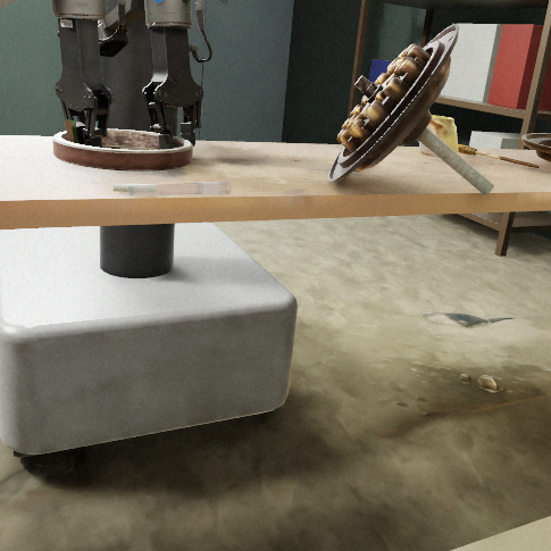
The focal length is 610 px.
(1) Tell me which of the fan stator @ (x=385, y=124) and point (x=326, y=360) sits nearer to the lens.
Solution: fan stator @ (x=385, y=124)
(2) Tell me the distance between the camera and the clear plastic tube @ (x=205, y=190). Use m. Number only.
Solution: 0.60
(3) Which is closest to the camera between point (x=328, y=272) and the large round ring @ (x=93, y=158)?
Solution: large round ring @ (x=93, y=158)
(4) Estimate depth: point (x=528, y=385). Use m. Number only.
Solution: 1.35
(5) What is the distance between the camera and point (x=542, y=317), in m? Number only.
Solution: 1.73
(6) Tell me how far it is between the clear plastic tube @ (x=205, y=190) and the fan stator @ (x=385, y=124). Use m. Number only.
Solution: 0.20
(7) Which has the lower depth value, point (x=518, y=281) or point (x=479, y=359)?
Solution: point (x=479, y=359)
